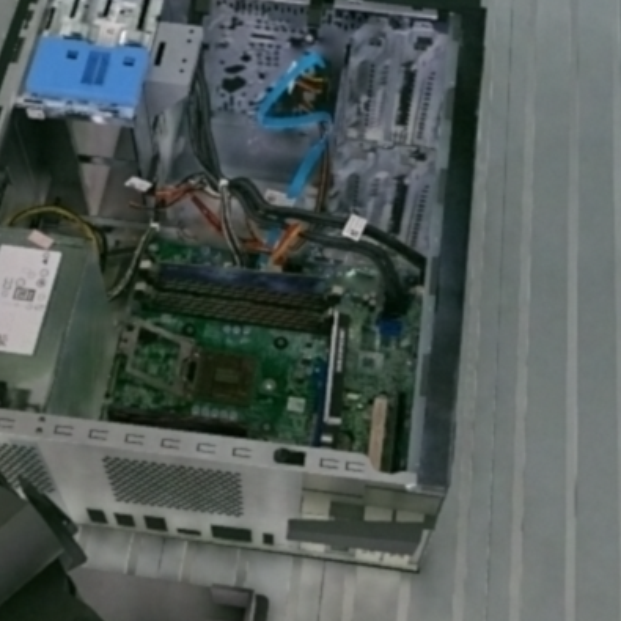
Straight-line distance, the spot at pixel x=123, y=541 to the blue cable near x=318, y=63: 37.9 cm.
The spot at pixel x=142, y=79 has a depth from the camera of 85.8 cm.
Looking through the camera, the blue cable near x=318, y=63 is about 81.9 cm away.
The spot at pixel x=113, y=334 appears at a camera distance of 91.0 cm.
The distance from the camera to the spot at pixel x=118, y=27 is 88.9 cm.
From the viewpoint of this photo, the spot at pixel x=123, y=541 is 85.6 cm away.
The estimated depth of the spot at pixel x=354, y=195 from the camera is 90.8 cm.
